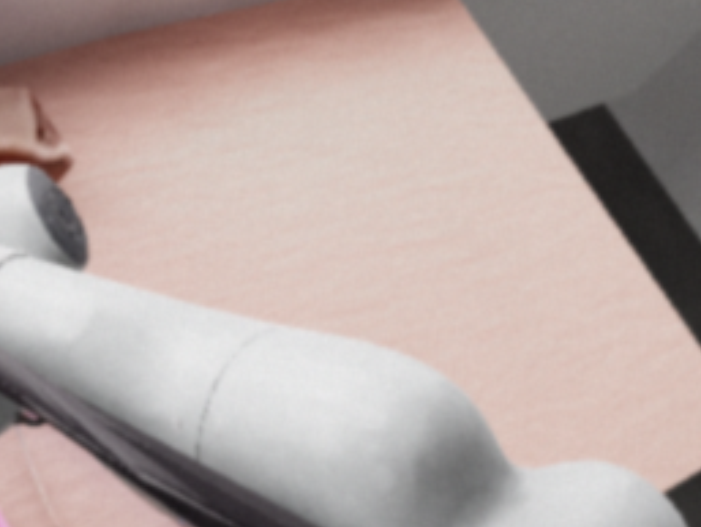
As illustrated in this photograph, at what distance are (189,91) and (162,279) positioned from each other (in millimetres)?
271

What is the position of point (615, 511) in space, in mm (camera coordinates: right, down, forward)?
(121, 114, 733)

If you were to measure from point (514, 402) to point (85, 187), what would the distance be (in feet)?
1.763

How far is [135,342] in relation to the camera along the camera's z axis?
75.6 centimetres

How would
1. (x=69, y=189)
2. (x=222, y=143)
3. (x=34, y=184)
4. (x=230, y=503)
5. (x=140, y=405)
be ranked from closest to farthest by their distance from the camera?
1. (x=230, y=503)
2. (x=140, y=405)
3. (x=34, y=184)
4. (x=69, y=189)
5. (x=222, y=143)

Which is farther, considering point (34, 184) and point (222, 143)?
point (222, 143)

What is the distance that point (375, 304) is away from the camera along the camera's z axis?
5.748 ft

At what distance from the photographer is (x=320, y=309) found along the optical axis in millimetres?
1702

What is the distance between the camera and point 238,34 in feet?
6.153

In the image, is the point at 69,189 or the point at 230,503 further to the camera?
the point at 69,189

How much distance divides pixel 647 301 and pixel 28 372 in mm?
1392

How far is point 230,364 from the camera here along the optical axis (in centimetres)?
73.8

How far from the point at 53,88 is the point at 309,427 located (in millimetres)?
1044

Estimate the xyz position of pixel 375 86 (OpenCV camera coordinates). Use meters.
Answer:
(0.029, -0.216, 1.961)

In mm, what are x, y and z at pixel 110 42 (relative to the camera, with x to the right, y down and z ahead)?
(-264, -243, 1751)

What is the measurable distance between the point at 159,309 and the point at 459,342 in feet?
3.433

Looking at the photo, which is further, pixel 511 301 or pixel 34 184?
pixel 511 301

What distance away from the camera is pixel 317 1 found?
1991mm

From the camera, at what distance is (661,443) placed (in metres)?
1.886

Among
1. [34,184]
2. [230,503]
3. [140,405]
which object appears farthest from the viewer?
[34,184]

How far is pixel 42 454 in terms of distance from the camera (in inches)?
55.61

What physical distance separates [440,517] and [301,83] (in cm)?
124.2

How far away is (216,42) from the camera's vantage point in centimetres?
184.7
